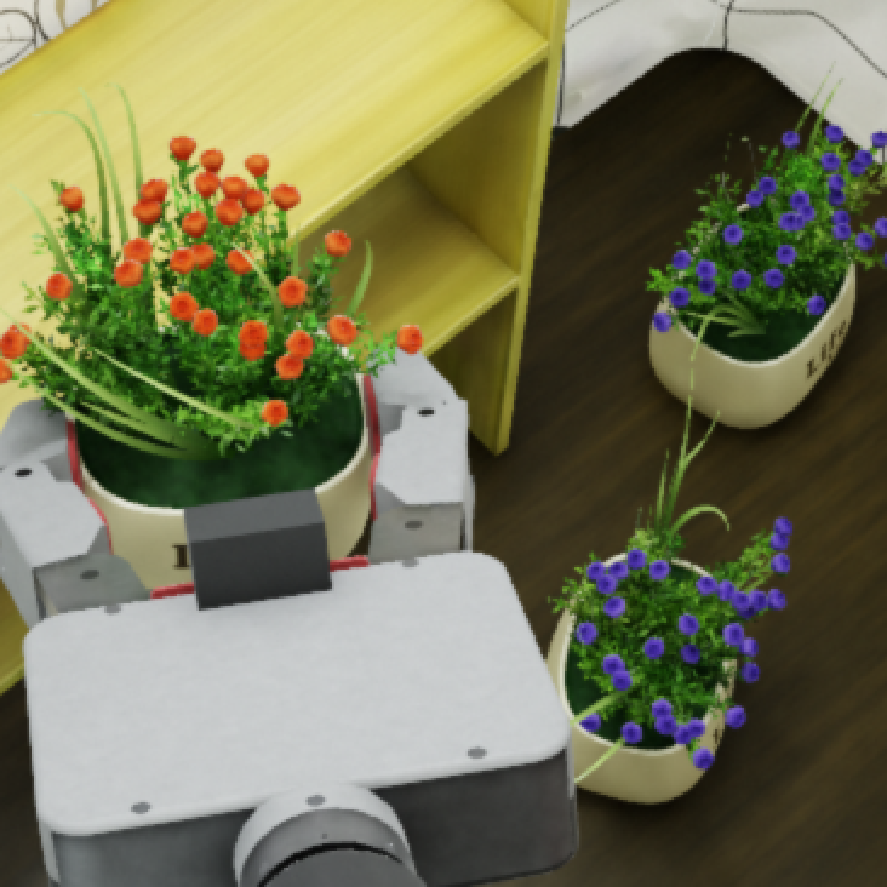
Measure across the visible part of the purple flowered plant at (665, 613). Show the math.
Actual span ≈ 9.3 cm
Endpoints: (591, 563), (758, 677)
Span in the image = √((758 - 591)² + (677 - 563)²) = 202 px
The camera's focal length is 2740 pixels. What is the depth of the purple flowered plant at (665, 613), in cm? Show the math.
Distance from the camera = focal length · actual span / span in the image = 2740 · 9.3 / 202 = 126.1 cm
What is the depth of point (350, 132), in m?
1.132
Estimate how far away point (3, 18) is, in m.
1.128
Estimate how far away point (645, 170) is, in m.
1.545
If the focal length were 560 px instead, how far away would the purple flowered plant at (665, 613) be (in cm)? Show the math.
Distance from the camera = focal length · actual span / span in the image = 560 · 9.3 / 202 = 25.8 cm
